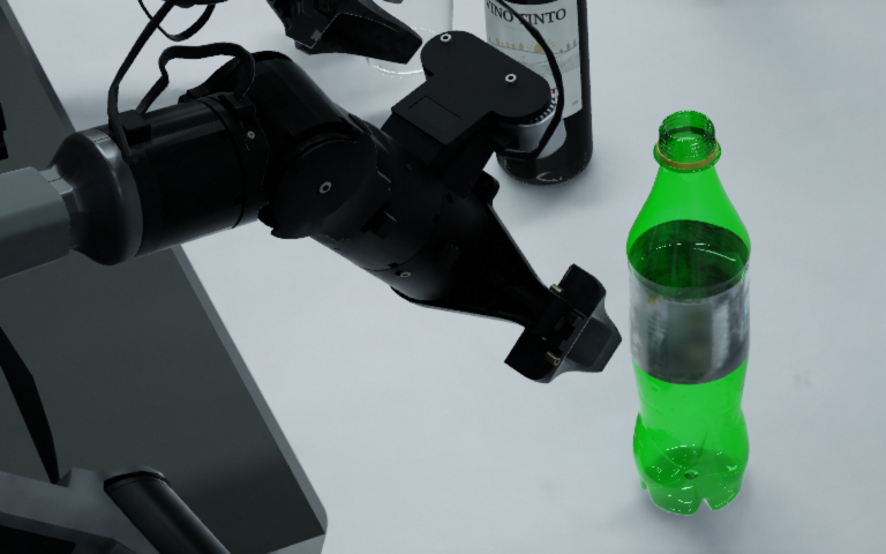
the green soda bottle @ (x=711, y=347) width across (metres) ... 0.06
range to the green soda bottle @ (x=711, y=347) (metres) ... 1.52
